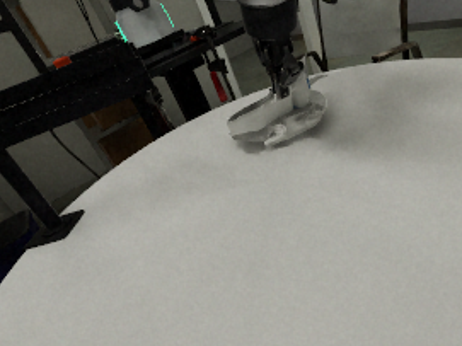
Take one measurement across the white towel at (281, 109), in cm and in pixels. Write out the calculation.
Actual size ≈ 8.7 cm
Endpoints: (268, 93), (300, 132)
Apparent size = √((300 − 268)² + (132 − 93)²) = 50 px
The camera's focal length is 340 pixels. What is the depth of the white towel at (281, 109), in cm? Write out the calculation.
Depth = focal length × actual size / apparent size = 340 × 8.7 / 50 = 59.2 cm
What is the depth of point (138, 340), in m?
0.34
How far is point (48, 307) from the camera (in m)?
0.43
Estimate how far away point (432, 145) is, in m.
0.45
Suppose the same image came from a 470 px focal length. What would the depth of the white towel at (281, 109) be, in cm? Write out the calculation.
Depth = focal length × actual size / apparent size = 470 × 8.7 / 50 = 81.8 cm
